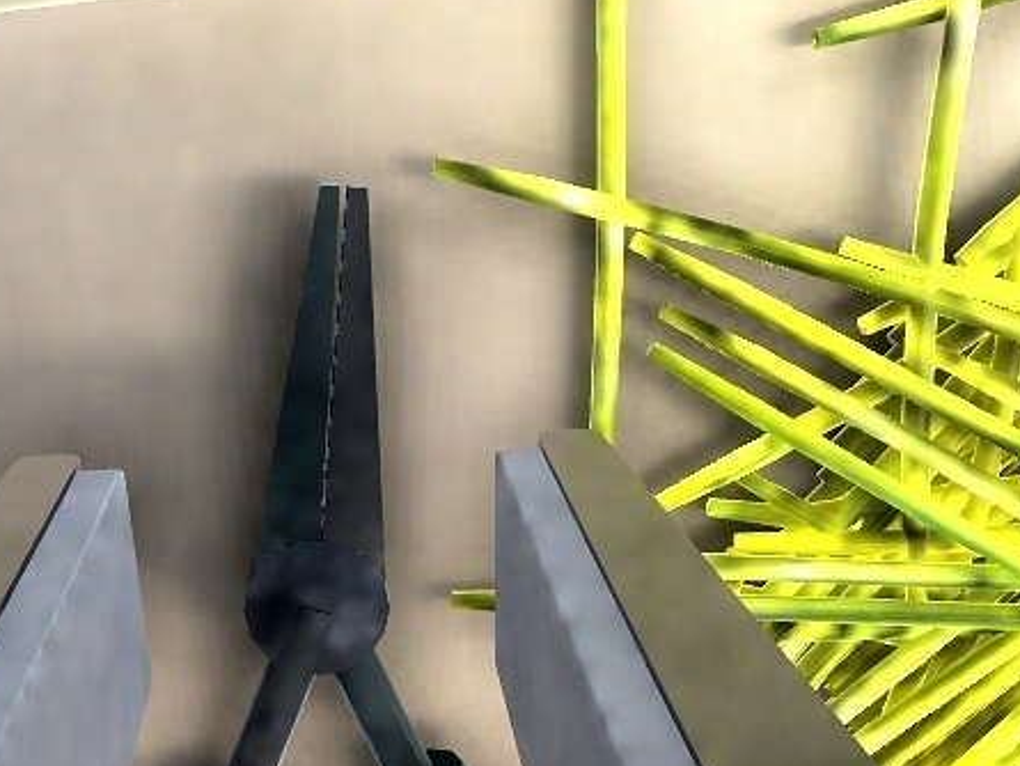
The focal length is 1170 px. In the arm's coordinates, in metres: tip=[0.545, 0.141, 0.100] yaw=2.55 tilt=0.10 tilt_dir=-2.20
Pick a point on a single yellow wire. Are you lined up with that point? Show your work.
Single yellow wire: pixel (615, 76)
Where the gripper would land: (318, 513)
Gap right in the image: about 0.025 m
Gap up in the image: about 0.033 m
Image right, in the arm's axes = (cos(yaw), sin(yaw)) = (cos(2.55), sin(2.55)) = (-0.830, 0.558)
Image up, in the arm's axes = (-sin(yaw), cos(yaw)) = (-0.558, -0.830)
Move = gap right * image right + gap up * image up = 0.025 * (-0.830, 0.558) + 0.033 * (-0.558, -0.830) = (-0.039, -0.013) m
Target = tip + move = (0.545, 0.141) + (-0.039, -0.013) = (0.506, 0.128) m
Distance to move = sqrt((-0.039)^2 + (-0.013)^2) = 0.041 m
Lined up (within 0.02 m)? 0.041 >= 0.02, so no
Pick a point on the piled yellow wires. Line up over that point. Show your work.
Piled yellow wires: pixel (927, 303)
Where the gripper would land: (318, 513)
Gap right in the image: about 0.050 m
Gap up in the image: about 0.015 m
Image right, in the arm's axes = (cos(yaw), sin(yaw)) = (cos(2.55), sin(2.55)) = (-0.830, 0.558)
Image up, in the arm's axes = (-sin(yaw), cos(yaw)) = (-0.558, -0.830)
Move = gap right * image right + gap up * image up = 0.050 * (-0.830, 0.558) + 0.015 * (-0.558, -0.830) = (-0.050, 0.015) m
Target = tip + move = (0.545, 0.141) + (-0.050, 0.015) = (0.495, 0.156) m
Distance to move = sqrt((-0.050)^2 + 0.015^2) = 0.052 m
Lined up before the move (within 0.02 m)? 0.052 >= 0.02, so no
